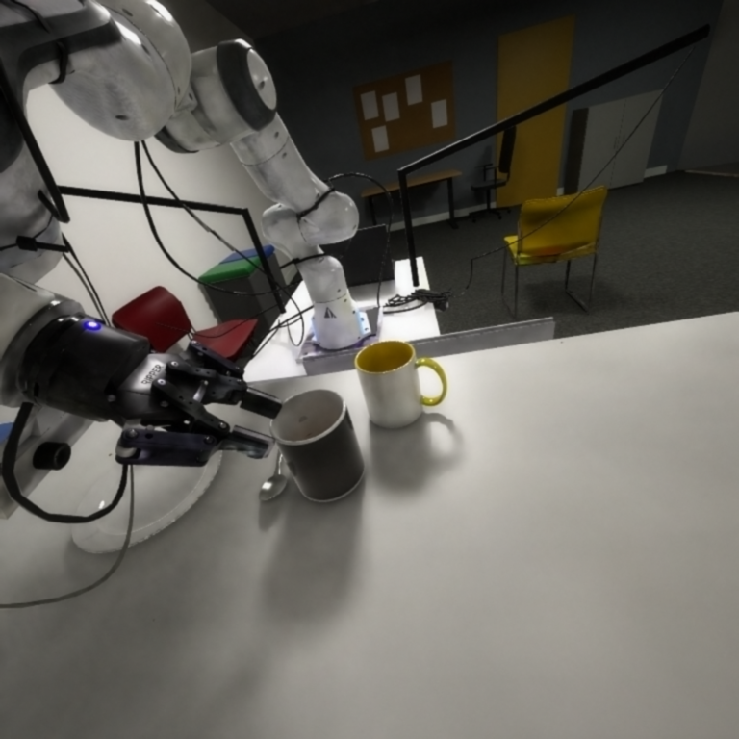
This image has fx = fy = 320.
* **camera-to-white mug at pixel (396, 379) distance:** 16.0 in
* **distance camera to the silver spoon at pixel (269, 493):** 15.6 in
* **line length pixel (50, 466) to the dark mug at pixel (314, 449):** 8.2 in
* **measured depth of the dark mug at pixel (314, 449):** 12.9 in
* **estimated depth of pixel (542, 339):** 29.5 in
* **pixel (341, 213) camera depth:** 29.0 in
* **front-most of pixel (244, 525), pixel (529, 522):** pixel (529, 522)
